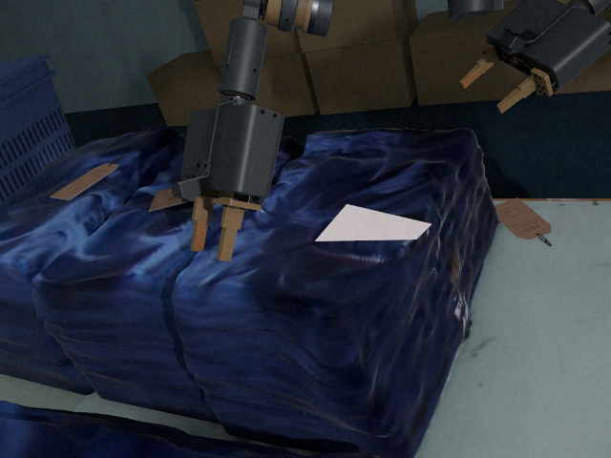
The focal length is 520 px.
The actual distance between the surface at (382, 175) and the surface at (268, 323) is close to 0.312 meters.
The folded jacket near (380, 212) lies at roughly 0.643 meters from the camera.
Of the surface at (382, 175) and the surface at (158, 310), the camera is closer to the surface at (158, 310).
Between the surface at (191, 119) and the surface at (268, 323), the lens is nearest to the surface at (268, 323).
